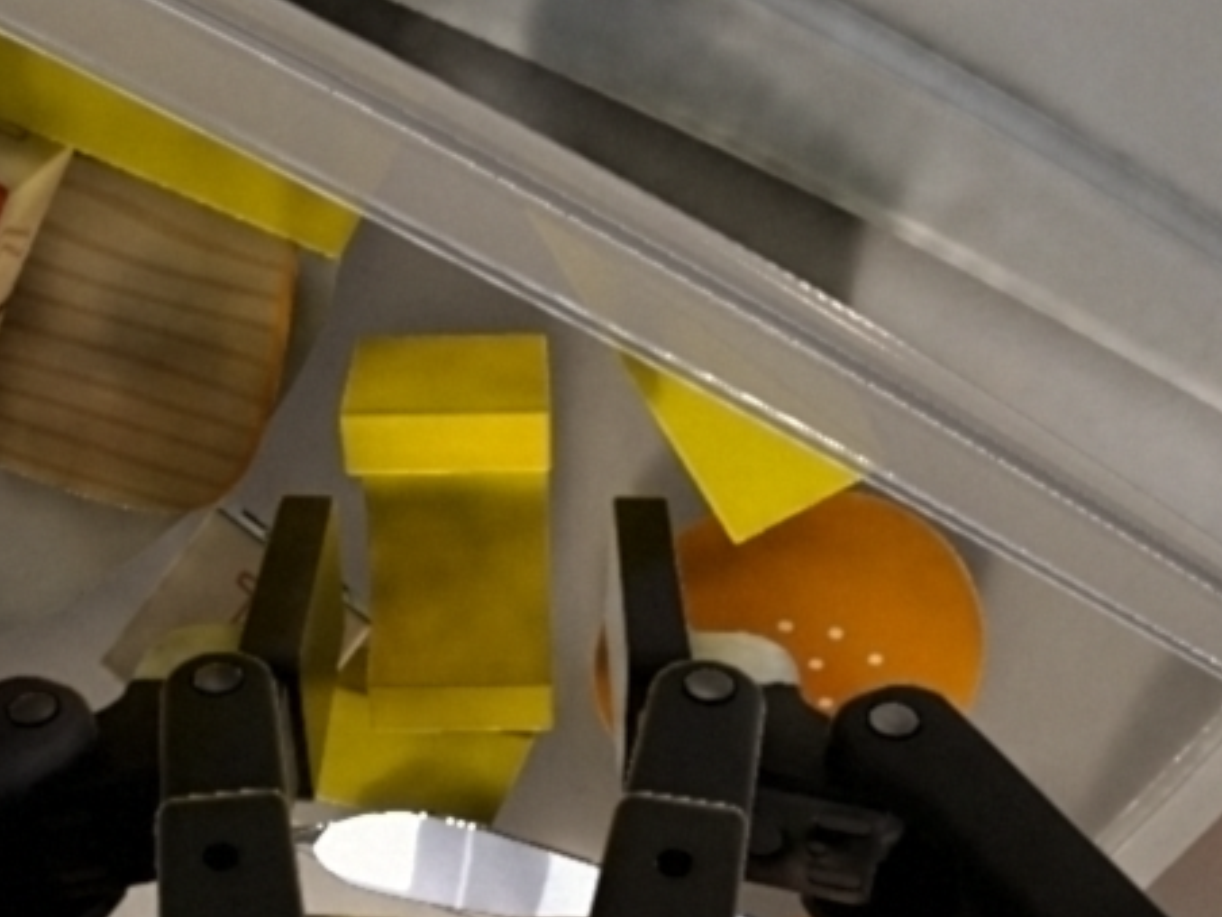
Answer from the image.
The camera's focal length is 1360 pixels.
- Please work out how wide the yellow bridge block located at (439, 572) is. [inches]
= 1.2
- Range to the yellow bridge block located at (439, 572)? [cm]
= 22.4
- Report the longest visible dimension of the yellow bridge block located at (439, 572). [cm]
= 6.4
